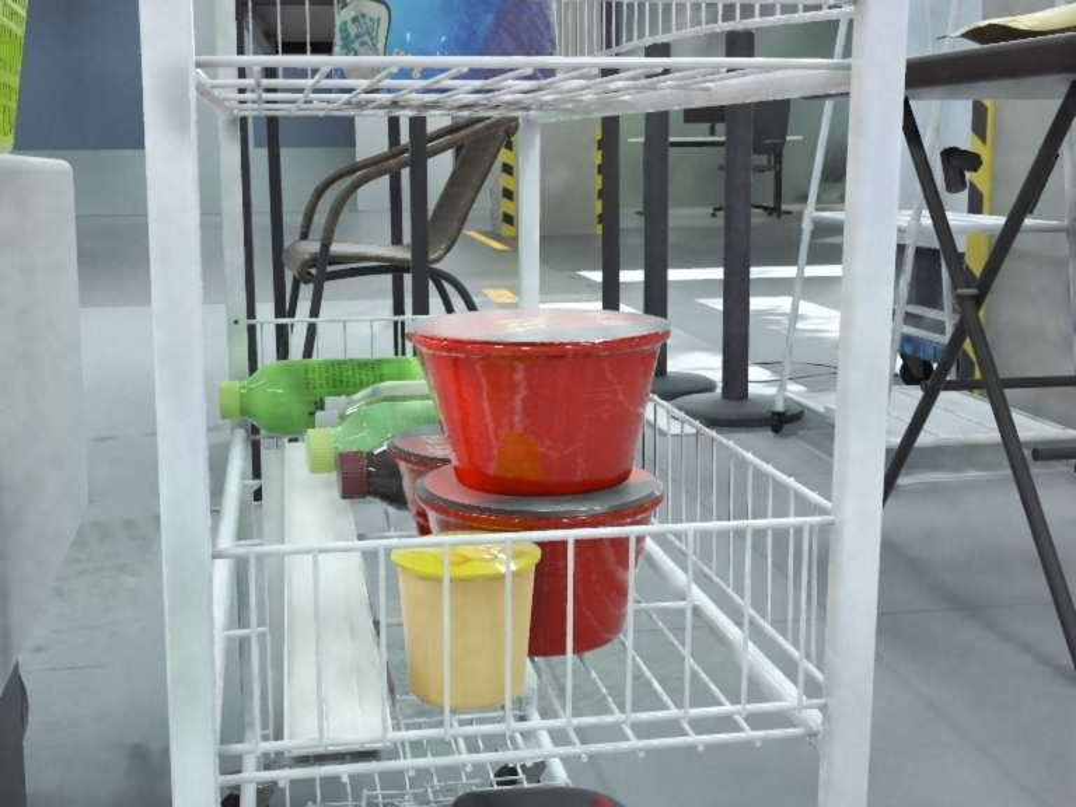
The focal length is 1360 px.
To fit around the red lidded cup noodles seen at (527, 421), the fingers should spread 98 millimeters.
